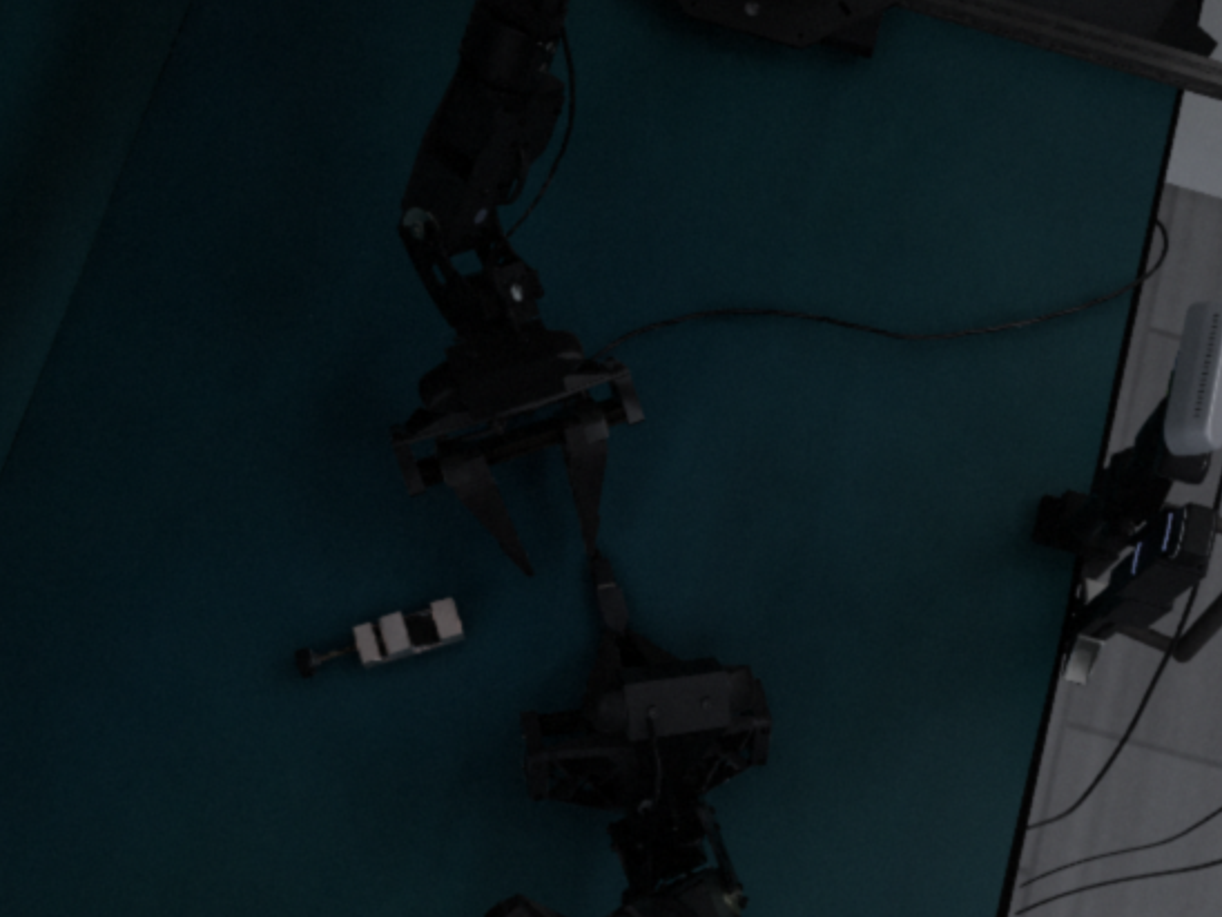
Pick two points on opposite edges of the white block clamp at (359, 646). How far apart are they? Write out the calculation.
Actual size ≈ 10.3 cm
Endpoints: (296, 665), (458, 617)
Size in pixels = √((458 − 296)² + (665 − 617)²) = 169 px
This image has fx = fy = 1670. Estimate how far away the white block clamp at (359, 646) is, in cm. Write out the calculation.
Distance from the camera = focal length × actual size / size in pixels = 1670 × 10.3 / 169 = 101.8 cm
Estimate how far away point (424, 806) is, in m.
1.055
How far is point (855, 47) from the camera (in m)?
1.209
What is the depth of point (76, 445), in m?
1.086
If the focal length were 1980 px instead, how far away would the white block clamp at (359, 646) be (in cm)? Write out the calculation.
Distance from the camera = focal length × actual size / size in pixels = 1980 × 10.3 / 169 = 120.7 cm
